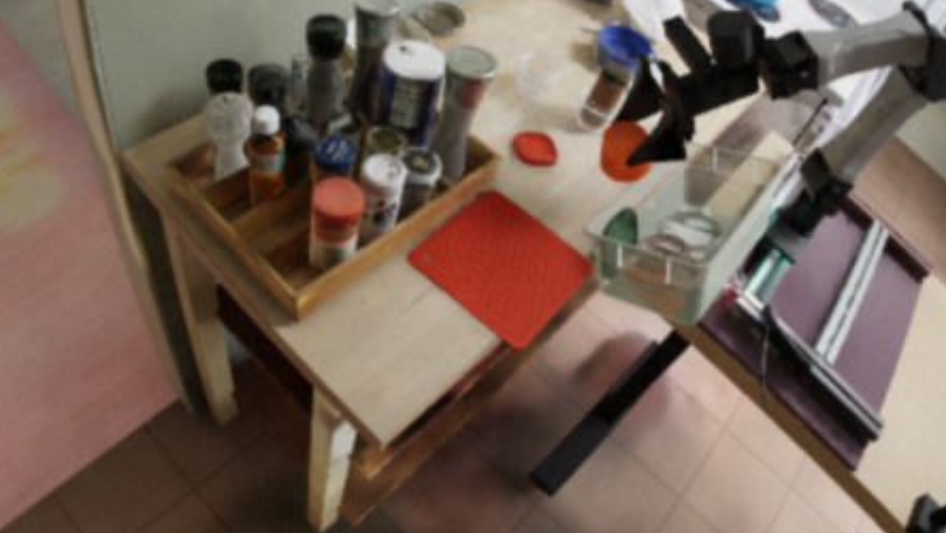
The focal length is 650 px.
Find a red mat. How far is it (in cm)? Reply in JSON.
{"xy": [478, 254], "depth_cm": 82.4}
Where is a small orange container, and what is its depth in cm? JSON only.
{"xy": [621, 143], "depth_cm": 82.1}
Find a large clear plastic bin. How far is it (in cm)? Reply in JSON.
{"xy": [734, 203], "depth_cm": 100.3}
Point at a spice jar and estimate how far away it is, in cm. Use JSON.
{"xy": [341, 239], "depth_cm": 70.1}
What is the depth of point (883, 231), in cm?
105.9
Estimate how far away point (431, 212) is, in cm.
80.3
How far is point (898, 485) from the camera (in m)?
0.78
